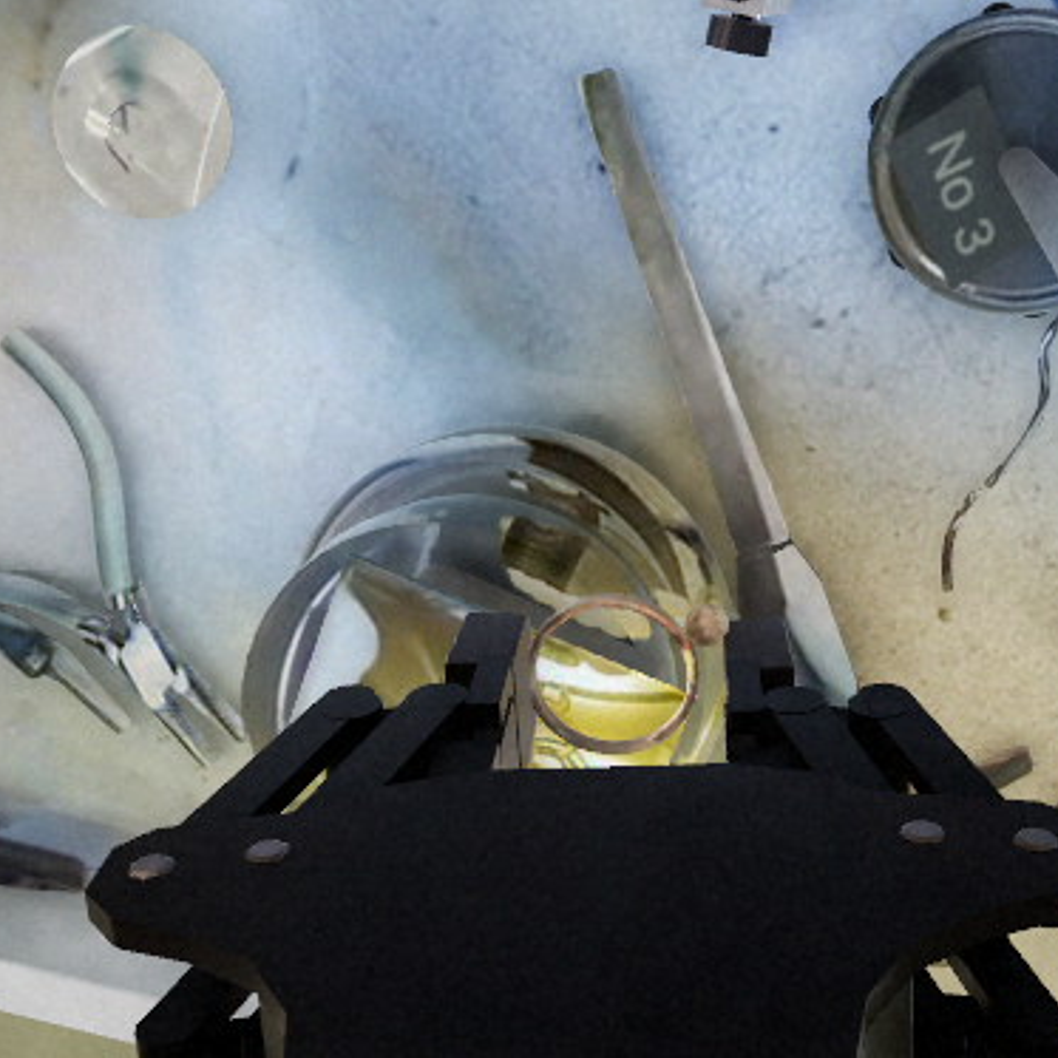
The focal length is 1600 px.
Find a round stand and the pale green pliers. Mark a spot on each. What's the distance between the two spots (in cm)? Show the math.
Round stand: at (1022, 109), depth ≈ 38.1 cm
Pale green pliers: at (143, 667), depth ≈ 45.9 cm
Difference in the image plane ≈ 27.5 cm
Depth difference = 45.9 − 38.1 = 7.8 cm
Total distance = √(difference in the image plane² + depth difference²) = √(27.5² + 7.8²) = 28.6 cm
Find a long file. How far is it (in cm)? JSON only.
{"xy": [667, 285], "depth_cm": 41.1}
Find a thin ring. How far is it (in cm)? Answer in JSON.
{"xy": [699, 619], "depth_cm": 20.3}
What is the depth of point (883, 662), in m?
0.44
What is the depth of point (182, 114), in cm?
41.7
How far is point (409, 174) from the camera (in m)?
0.42
